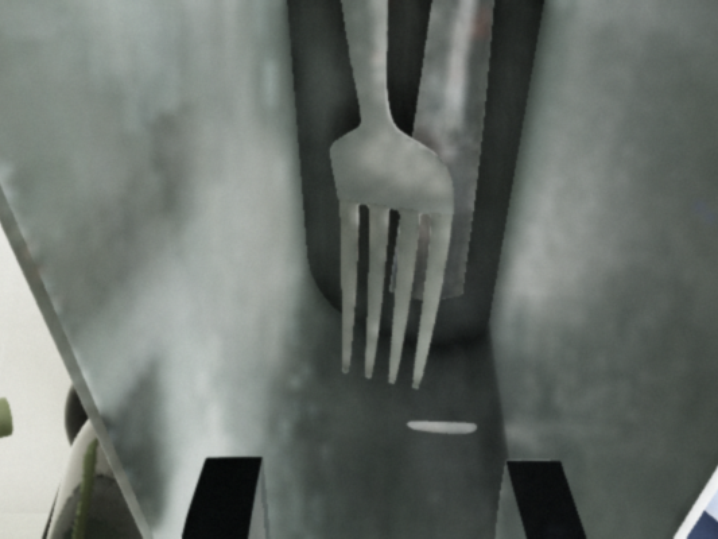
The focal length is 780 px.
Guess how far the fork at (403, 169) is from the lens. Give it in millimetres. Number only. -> 169
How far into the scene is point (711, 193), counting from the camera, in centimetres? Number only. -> 8.3
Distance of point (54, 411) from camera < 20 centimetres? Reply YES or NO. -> NO.
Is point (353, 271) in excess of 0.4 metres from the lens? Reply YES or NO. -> NO.
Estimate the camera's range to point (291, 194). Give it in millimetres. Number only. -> 177
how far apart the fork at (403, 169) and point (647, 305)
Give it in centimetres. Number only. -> 7.8
